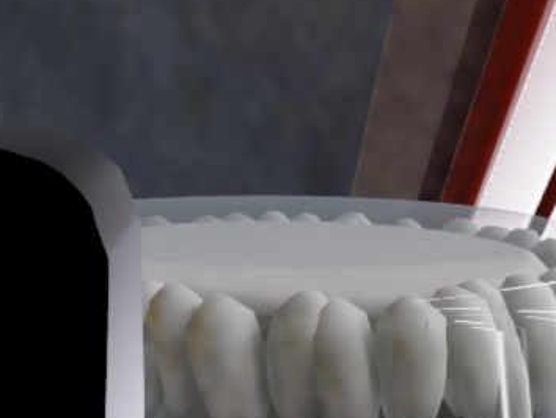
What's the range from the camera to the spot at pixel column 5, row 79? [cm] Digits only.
38.6
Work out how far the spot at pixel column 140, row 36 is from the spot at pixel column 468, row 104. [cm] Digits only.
13.6
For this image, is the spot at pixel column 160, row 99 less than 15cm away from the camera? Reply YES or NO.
NO
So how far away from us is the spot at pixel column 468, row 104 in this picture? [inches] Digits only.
7.5
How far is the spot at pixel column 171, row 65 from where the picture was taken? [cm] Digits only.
30.0
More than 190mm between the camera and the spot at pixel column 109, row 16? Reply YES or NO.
YES
